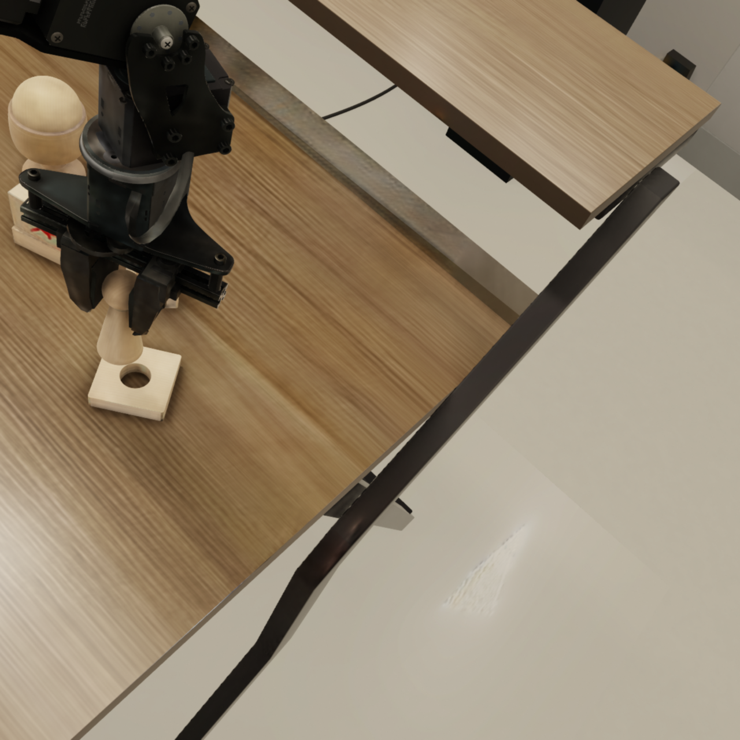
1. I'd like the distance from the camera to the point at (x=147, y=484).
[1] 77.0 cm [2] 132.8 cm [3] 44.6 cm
[3]
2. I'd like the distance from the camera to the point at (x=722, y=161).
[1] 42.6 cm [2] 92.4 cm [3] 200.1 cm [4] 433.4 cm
[3]
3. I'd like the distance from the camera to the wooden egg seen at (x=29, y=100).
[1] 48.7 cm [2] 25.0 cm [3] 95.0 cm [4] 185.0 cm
[1]
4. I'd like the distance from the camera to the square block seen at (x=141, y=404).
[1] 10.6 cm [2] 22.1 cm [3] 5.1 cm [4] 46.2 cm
[4]
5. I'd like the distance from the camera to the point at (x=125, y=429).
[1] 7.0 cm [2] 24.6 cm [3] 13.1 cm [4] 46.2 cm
[4]
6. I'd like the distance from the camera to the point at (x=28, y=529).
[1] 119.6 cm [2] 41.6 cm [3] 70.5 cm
[2]
